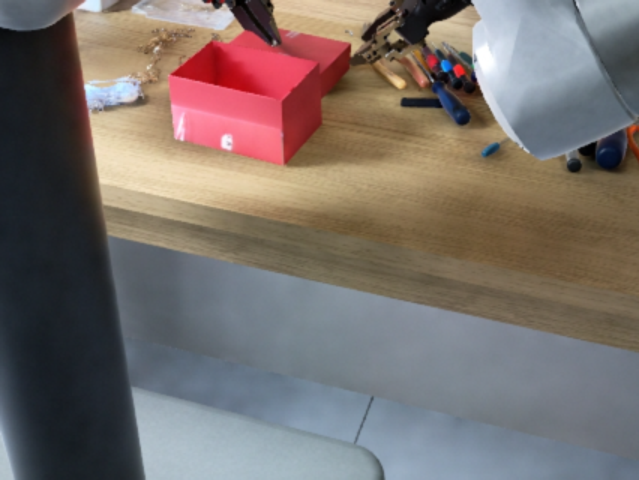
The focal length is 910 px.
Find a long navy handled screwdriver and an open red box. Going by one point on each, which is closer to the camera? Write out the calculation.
Long navy handled screwdriver: pixel (452, 99), depth ≈ 101.8 cm
Open red box: pixel (224, 101), depth ≈ 90.1 cm
Comparison: 90.1 < 101.8
Closer: open red box
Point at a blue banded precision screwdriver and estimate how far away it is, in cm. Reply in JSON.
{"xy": [449, 66], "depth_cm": 110.3}
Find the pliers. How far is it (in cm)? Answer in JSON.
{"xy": [425, 81], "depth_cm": 107.3}
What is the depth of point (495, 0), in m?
0.46
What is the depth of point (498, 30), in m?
0.47
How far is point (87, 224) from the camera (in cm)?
75.4
